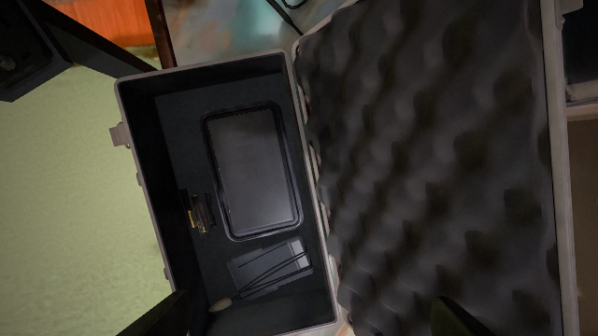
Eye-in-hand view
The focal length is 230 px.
1. End effector frame, image vertical: up or down toward the black cable at pixel (x=281, y=9)?
Up
2. State the distance between the gripper fingertips and the spot at pixel (x=501, y=25). [centimeters] A rough figure will do.
About 13 cm
3. Camera distance of the flat black box at pixel (x=240, y=165), in centimeters? A rough figure will do.
About 24 cm
4. left or right of the gripper, the black cable at pixel (x=281, y=9)?
Left
5. Would the hand remain short of the spot at pixel (x=443, y=232) following a 3 cm forward move along its axis?
Yes
6. Do we move right or left to line up with the dark rectangular pack at pixel (x=249, y=265)?
Left
7. tcp to the dark rectangular pack at pixel (x=249, y=265) along the approach axis, how far
[centimeters] A rough figure will do.
About 13 cm
8. Estimate how far the small metallic cylinder at pixel (x=199, y=210) sits to the left or right of the gripper tips. [centimeters] A rough figure will do.
12 cm to the left
